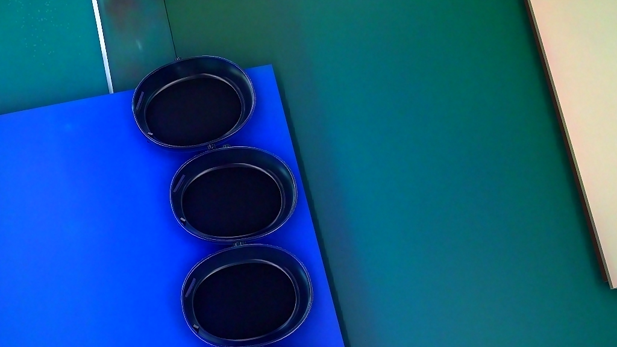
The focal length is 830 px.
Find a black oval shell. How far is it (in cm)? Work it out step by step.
Position in the image: (194, 88)
Edge pixels: (132, 108), (256, 98)
Span in the image = √((256 − 132)² + (108 − 98)²) = 124 px
Real span ≈ 9.7 cm
Distance = focal length × real span ÷ span in the image = 830 × 9.7 ÷ 124 = 64.9 cm
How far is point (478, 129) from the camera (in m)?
0.724
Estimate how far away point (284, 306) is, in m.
0.627
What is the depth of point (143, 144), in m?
0.655
